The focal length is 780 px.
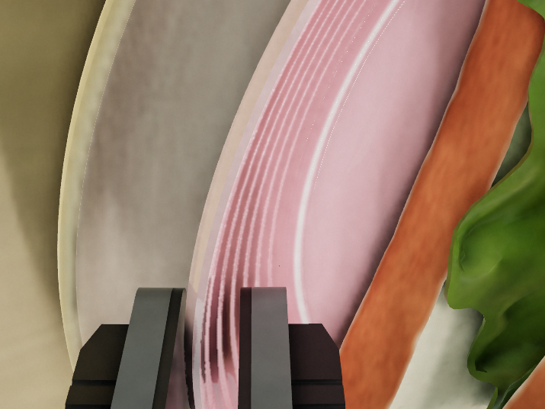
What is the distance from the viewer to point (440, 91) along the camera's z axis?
0.132 metres

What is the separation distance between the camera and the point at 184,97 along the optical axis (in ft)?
0.424

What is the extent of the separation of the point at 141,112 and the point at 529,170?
0.061m

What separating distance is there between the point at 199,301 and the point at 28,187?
0.044 m

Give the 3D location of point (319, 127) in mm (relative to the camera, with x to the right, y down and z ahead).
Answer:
(7, -12, 122)

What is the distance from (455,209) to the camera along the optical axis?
0.427 feet

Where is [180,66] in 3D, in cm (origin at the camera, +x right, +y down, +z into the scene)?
(-1.5, -2.2, 12.6)

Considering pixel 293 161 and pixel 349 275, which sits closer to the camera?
pixel 293 161

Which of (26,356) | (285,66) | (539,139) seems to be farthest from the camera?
(26,356)

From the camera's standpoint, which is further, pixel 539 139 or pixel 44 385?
pixel 44 385

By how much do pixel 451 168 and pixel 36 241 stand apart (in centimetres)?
7.3

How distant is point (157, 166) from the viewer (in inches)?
5.27

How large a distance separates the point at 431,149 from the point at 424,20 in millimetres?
24

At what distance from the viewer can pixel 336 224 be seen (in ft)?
0.454

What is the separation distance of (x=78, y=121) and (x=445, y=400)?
0.295 ft

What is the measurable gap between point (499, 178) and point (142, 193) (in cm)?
6.0

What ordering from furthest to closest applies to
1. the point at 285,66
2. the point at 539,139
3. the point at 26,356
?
the point at 26,356
the point at 539,139
the point at 285,66

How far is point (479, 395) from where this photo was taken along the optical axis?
0.155 metres

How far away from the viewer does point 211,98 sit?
132 mm

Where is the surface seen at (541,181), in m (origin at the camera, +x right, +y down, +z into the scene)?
(0.041, -0.004, 0.118)

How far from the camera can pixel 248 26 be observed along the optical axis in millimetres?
128

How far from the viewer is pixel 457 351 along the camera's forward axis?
0.144 meters
